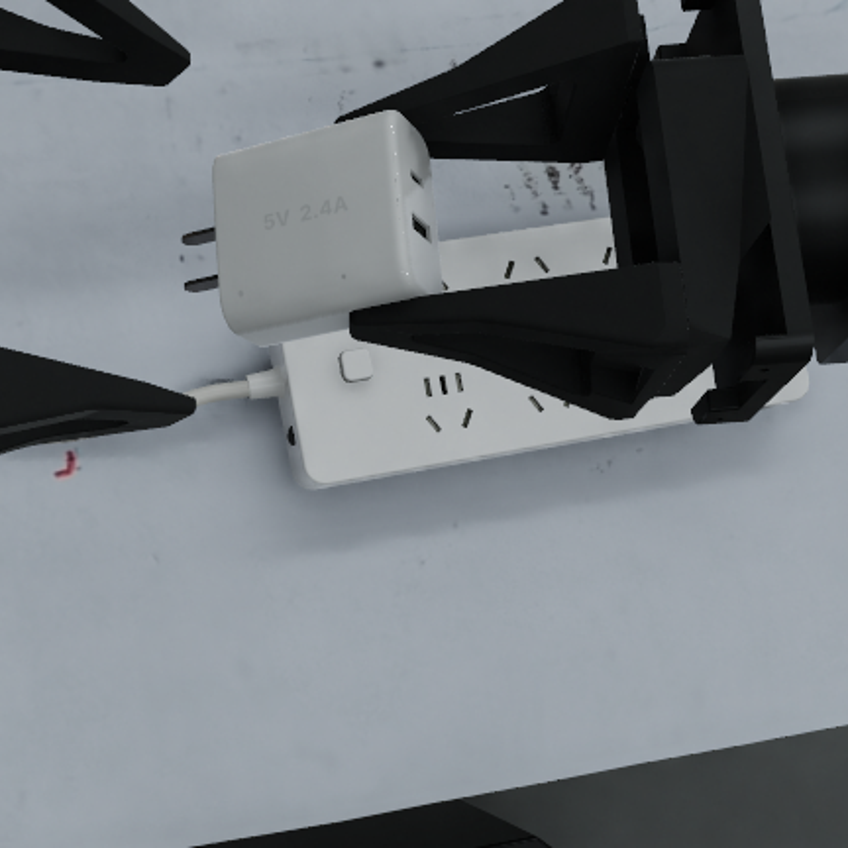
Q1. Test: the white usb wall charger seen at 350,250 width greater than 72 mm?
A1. No

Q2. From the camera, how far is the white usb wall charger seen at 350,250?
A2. 350 mm

